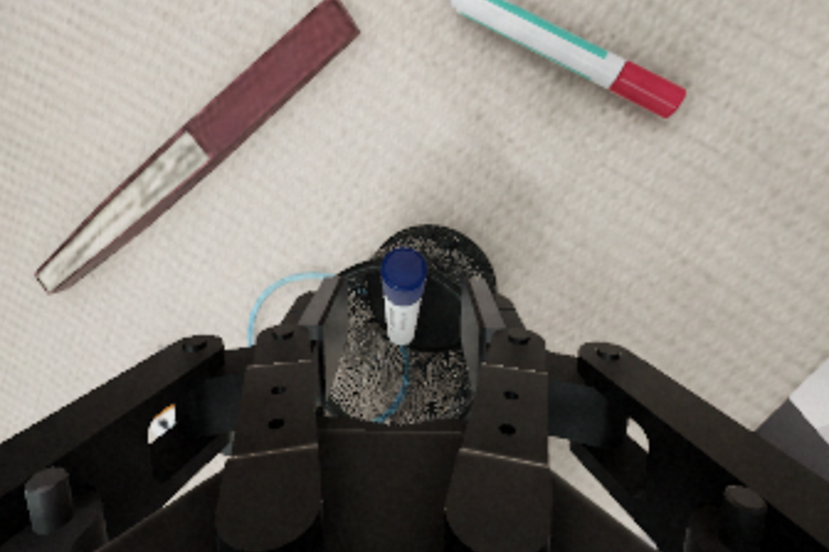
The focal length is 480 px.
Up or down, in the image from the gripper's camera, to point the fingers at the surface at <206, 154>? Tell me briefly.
Up, toward the surface at <206, 154>.
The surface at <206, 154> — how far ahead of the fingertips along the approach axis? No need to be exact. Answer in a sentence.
It's 19cm.
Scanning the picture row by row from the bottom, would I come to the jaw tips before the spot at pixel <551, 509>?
No.
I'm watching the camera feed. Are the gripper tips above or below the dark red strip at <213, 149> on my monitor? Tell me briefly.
In the 2D image, the gripper tips are below the dark red strip at <213, 149>.
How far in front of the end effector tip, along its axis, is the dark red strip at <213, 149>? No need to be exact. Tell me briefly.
Approx. 19cm.
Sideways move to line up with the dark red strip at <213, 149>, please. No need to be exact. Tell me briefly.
Estimate: 14cm left.
